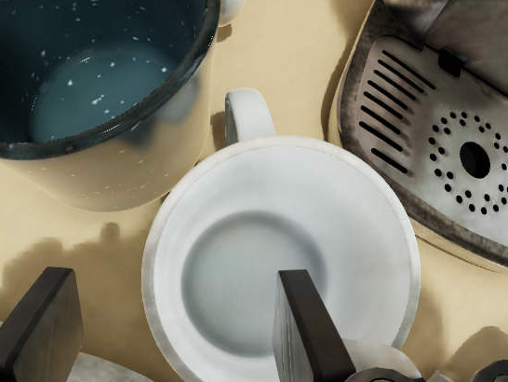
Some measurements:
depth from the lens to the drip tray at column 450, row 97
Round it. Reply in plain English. 19 centimetres.
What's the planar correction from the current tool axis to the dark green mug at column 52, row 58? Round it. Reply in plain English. Correction is 7 centimetres left and 7 centimetres up.
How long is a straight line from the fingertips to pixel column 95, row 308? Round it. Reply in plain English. I'd put it at 10 centimetres.
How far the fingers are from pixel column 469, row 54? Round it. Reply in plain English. 20 centimetres in a straight line.
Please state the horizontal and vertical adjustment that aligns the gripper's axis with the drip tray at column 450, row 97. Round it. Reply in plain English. You'd move 14 centimetres right and 5 centimetres up.
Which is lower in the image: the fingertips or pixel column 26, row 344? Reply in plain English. Pixel column 26, row 344 is lower in the image.
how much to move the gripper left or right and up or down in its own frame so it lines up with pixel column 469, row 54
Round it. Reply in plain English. Shift 15 centimetres right and 8 centimetres up.
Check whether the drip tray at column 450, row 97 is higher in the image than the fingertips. Yes.
